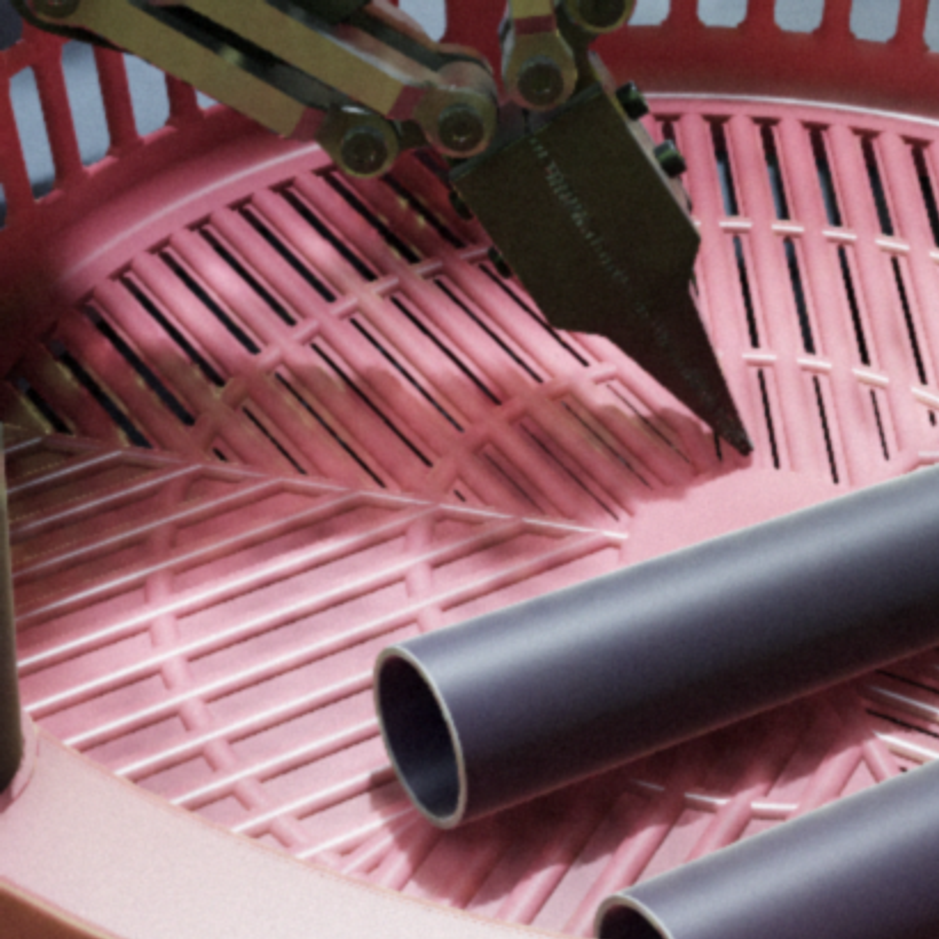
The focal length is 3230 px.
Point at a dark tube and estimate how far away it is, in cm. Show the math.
Pixel: (750, 608)
Edges: (862, 488), (917, 652)
Apparent span = sqrt((917 - 862)**2 + (652 - 488)**2) = 173 px
True span ~ 2.3 cm
Depth = focal length * true span / apparent span = 3230 * 2.3 / 173 = 42.9 cm
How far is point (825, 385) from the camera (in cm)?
48.7
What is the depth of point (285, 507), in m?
0.454
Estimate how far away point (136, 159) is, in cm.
50.0
